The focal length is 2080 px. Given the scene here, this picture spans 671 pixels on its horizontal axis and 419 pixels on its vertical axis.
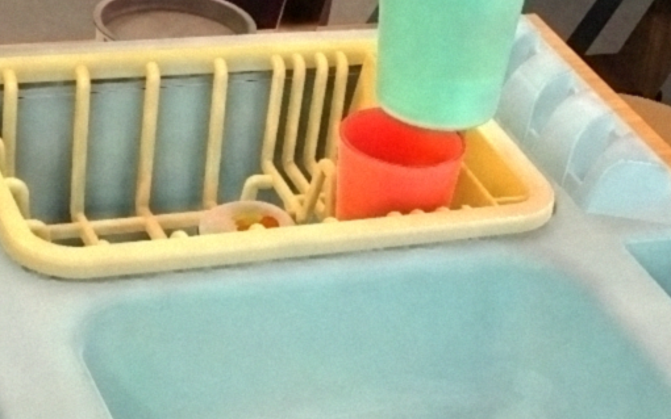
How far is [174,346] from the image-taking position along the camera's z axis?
2.097ft

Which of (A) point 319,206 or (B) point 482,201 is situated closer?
(B) point 482,201

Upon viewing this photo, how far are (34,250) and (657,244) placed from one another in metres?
0.210

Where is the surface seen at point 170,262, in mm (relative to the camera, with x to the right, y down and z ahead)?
(-50, 16, 637)

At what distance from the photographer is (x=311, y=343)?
0.658 metres

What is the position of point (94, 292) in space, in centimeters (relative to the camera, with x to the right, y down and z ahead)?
(-7.2, 2.5, 62.4)

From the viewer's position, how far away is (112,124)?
748 mm

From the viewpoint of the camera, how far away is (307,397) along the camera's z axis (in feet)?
2.181

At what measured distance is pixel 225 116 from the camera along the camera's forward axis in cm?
76.6

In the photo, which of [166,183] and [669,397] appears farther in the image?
[166,183]

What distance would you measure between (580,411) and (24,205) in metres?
0.189

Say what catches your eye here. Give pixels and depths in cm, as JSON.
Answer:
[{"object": "green cup", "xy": [436, 83], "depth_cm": 62.8}, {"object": "yellow dish rack", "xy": [482, 193], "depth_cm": 69.5}]

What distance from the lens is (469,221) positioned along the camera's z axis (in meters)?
0.674

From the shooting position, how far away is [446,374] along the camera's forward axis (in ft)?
2.239

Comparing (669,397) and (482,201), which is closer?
(669,397)

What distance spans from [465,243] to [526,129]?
8.0 cm

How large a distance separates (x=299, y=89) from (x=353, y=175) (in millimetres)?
87

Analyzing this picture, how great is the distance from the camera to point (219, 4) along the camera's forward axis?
2.876 ft
